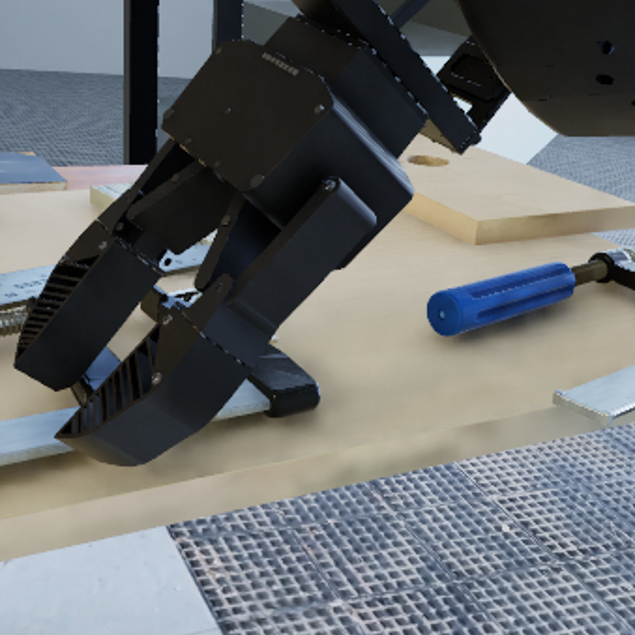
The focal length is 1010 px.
**Question:** Checking: how far is the spot at pixel <394, 581> from my camera right now, in cm? Roughly is fine.
**Answer:** The spot at pixel <394, 581> lies at roughly 168 cm from the camera.

**Question:** Is the gap between the camera and the spot at pixel <566, 521> smaller than 100 cm? Answer yes or no.
**Answer:** no

**Question:** How far does the spot at pixel <375, 120> sit from the spot at pixel <619, 270>, in cm? Roughly is fine.
**Answer:** From the spot at pixel <619, 270> to the spot at pixel <375, 120> it is 28 cm.

